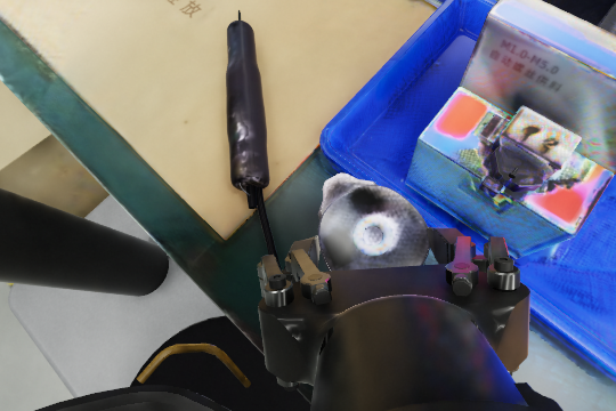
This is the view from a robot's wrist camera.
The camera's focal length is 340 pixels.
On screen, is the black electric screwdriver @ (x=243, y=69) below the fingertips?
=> no
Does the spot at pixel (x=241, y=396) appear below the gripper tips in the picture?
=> yes
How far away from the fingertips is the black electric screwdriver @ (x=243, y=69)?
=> 23.0 cm
